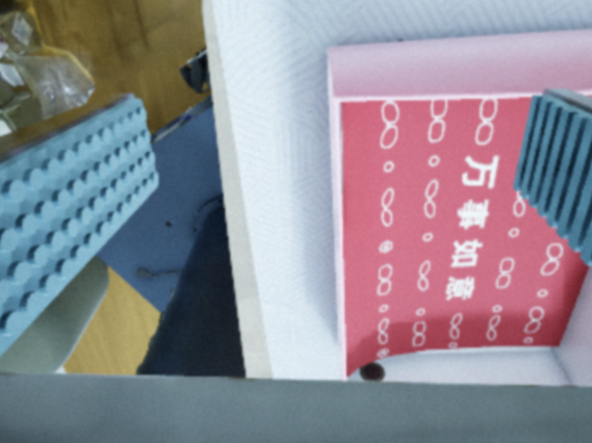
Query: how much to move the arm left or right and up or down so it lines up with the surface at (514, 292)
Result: right: 15.3 cm and down: 18.6 cm
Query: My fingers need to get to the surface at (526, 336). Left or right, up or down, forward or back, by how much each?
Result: right: 17.6 cm, down: 23.6 cm and forward: 17.6 cm
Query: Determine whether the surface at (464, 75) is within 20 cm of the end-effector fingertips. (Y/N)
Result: Y
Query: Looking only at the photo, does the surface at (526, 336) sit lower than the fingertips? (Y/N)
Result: Y
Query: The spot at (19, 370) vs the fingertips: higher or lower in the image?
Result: lower
